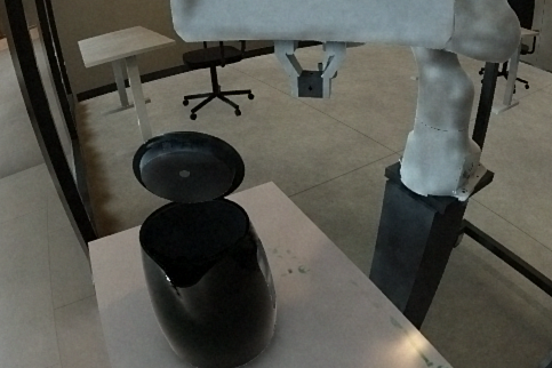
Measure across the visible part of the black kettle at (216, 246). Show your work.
Real size ≈ 12.2 cm
Opposite edges: (142, 265), (258, 236)
Apparent size = √((258 - 142)² + (265 - 236)²) = 120 px
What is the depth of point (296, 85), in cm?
26.5
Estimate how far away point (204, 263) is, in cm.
32.7
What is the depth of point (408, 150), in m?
0.71
